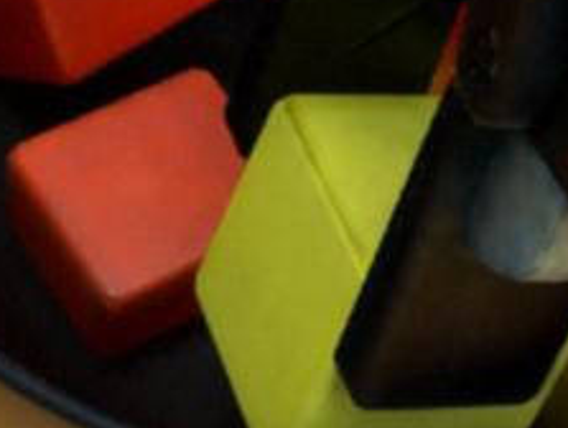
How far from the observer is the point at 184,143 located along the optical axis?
10.10 inches

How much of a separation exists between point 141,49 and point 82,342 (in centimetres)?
5.2

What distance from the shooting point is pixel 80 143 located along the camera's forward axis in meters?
0.253

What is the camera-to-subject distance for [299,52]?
0.206 meters

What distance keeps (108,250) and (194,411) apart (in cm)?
2.6

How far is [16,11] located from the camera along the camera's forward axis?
0.838 ft

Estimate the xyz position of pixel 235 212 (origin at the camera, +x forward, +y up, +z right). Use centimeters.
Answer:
(21.3, 0.0, -0.6)

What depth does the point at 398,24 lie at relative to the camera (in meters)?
0.207

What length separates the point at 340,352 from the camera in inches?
7.33

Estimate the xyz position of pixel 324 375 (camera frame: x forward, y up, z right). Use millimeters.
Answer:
(191, -17, 4)

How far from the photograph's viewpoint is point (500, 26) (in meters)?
0.154

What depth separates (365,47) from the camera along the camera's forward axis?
0.207 metres

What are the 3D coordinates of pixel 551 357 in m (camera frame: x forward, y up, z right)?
(0.188, -0.015, 0.027)

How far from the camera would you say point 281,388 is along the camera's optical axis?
198 mm

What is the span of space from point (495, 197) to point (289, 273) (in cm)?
4.0
